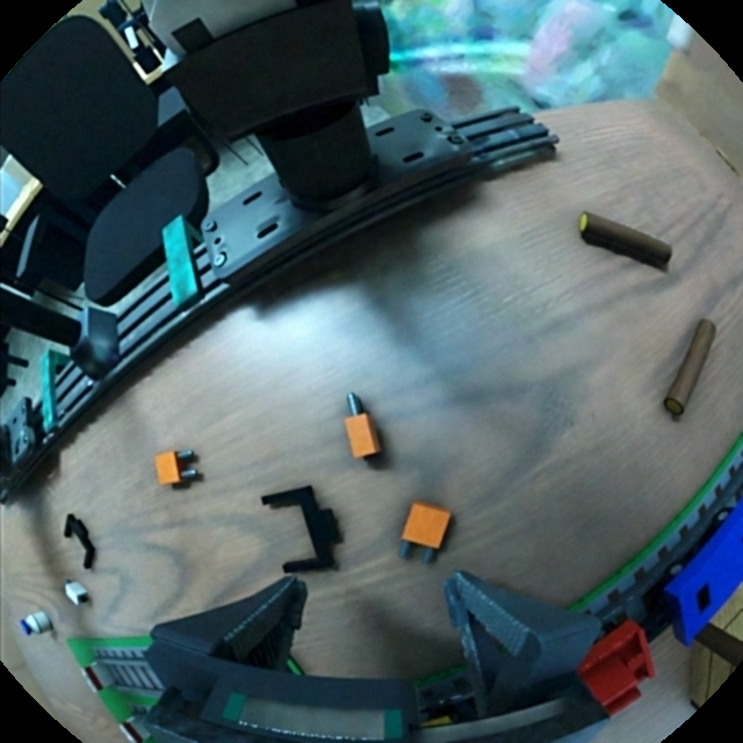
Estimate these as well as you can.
Q1. does the gripper need to shift right to line up with the log at pixel column 704, row 330
(yes/no)
A1. Yes

Q2. For this frame, decide whether the end effector is aligned with the black bracket at pixel column 323, row 527 to within 5 cm. (yes/no)
A2. Yes

Q3. How much more forward travel do the fingers need to be level with the surface at column 513, row 527?
A3. 4.2 cm

